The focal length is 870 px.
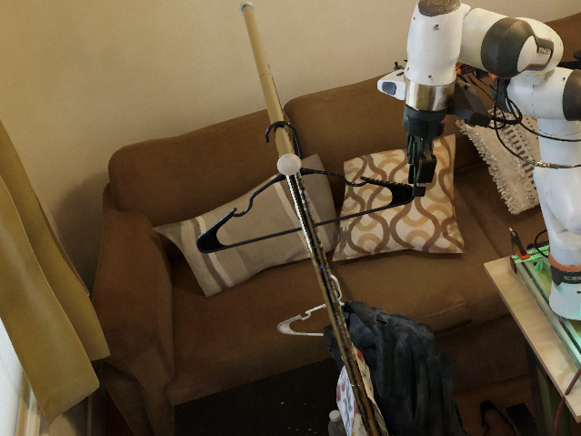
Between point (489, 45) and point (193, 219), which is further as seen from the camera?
point (193, 219)

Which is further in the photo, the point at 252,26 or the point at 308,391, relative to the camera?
the point at 308,391

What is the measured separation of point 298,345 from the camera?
281.7cm

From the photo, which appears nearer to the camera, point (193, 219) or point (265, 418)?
point (265, 418)

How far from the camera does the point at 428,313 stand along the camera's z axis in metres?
2.805

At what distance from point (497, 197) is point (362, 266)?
589 mm

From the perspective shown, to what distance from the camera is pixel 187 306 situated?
3.134 metres

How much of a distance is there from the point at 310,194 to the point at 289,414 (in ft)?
3.006

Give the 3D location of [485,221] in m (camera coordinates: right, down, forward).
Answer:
(0.700, 0.013, 3.108)

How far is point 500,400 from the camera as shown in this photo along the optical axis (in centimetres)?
299.8

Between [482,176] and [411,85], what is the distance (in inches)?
77.67

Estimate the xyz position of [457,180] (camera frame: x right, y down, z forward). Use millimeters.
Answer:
(652, -145, 3367)

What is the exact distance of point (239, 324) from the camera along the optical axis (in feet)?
9.733

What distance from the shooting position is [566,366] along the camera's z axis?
2.100m

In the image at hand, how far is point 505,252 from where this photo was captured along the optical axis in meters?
2.939

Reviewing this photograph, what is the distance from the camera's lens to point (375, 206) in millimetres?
3087

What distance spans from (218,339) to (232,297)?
20.8 cm
